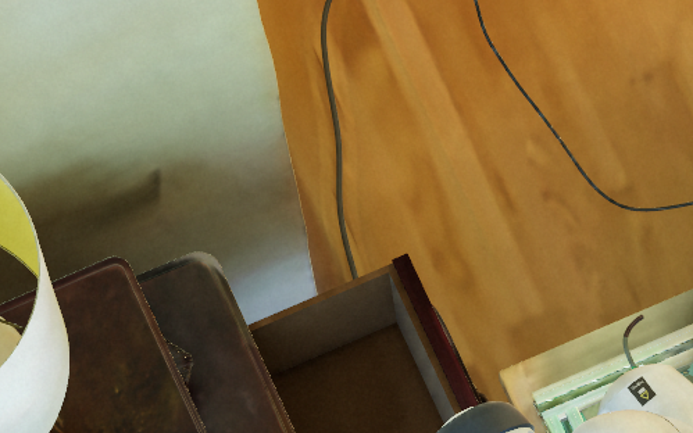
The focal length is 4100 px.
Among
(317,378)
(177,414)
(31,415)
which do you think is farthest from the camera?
(317,378)

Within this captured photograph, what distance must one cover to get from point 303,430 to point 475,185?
33.47 inches

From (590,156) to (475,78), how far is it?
0.620 ft

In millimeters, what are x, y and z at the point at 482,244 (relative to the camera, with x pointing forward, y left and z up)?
(5346, -178, -37)

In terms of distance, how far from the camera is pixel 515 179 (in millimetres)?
5375

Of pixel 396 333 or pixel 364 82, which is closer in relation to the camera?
pixel 396 333

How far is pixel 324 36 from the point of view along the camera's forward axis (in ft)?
17.90

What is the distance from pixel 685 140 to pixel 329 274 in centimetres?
50.0

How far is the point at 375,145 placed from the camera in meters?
5.41

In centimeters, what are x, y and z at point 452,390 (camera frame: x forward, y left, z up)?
(443.4, -11.4, -18.9)

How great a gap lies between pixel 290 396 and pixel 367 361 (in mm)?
95

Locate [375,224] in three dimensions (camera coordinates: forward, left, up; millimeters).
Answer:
(5366, -38, -10)

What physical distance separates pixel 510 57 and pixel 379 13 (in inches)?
7.35

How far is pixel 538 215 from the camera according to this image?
5.36 meters

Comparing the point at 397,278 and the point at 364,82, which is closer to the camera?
the point at 397,278

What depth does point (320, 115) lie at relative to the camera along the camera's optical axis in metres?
5.42

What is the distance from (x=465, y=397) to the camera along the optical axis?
4.42 meters

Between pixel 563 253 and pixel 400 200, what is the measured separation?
22.6cm

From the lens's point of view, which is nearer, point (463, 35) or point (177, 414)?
point (177, 414)

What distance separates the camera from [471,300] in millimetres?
5320

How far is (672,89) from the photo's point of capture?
5406 millimetres

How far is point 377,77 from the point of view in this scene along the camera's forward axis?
5.44m

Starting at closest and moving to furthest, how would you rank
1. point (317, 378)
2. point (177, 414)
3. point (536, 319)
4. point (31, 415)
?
point (31, 415) < point (177, 414) < point (317, 378) < point (536, 319)
